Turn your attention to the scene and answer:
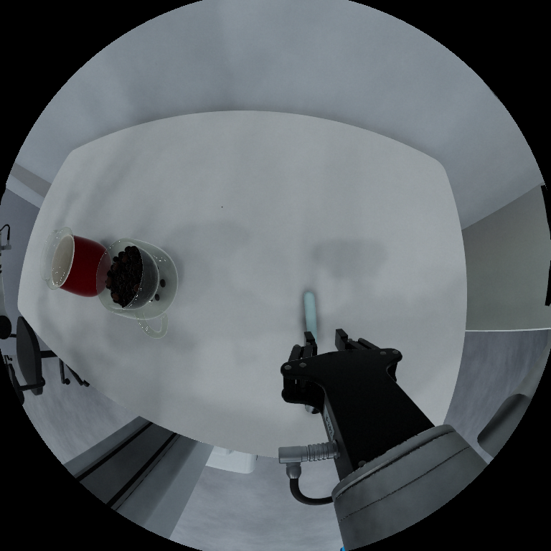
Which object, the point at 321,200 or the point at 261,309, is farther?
the point at 321,200

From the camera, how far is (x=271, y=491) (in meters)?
0.723

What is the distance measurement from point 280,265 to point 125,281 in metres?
0.190

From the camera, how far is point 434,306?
233 millimetres

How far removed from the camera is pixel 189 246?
25.0 centimetres

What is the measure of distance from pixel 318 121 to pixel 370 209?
220mm

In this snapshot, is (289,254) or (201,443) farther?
(201,443)

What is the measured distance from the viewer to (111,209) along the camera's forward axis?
0.874ft

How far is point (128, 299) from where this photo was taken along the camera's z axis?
17.7 cm

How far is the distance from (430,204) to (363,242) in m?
0.186

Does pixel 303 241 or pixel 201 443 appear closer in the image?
pixel 303 241

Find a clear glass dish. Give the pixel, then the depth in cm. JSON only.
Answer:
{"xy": [54, 255], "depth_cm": 15.8}

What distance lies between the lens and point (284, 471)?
766 mm

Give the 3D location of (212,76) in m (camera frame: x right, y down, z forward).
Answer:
(-0.124, -0.394, 0.230)

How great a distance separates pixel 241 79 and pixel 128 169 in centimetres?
29.3

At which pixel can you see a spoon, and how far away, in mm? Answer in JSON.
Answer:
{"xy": [310, 305], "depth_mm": 224}

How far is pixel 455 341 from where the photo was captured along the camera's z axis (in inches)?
8.69

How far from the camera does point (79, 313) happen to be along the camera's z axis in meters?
0.228

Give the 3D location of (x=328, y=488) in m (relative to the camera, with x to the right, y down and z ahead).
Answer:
(0.361, 1.440, 0.718)
